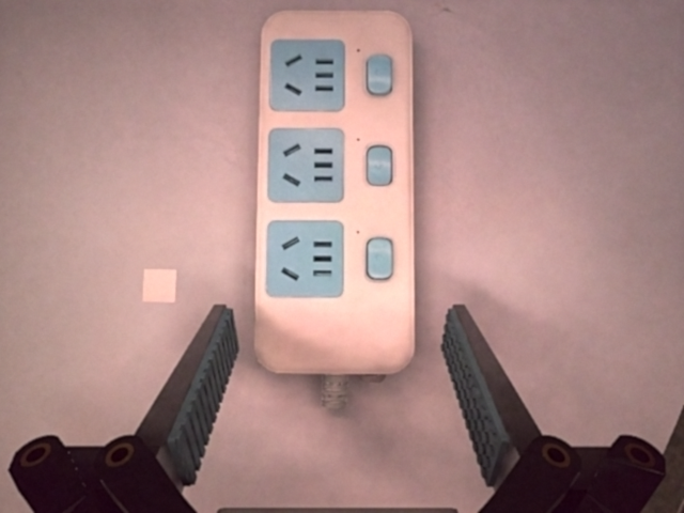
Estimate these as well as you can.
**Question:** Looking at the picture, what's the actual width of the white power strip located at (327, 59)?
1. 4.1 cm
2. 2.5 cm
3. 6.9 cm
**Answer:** 3.

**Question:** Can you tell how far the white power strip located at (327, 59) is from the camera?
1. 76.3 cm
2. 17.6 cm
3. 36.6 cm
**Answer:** 2.

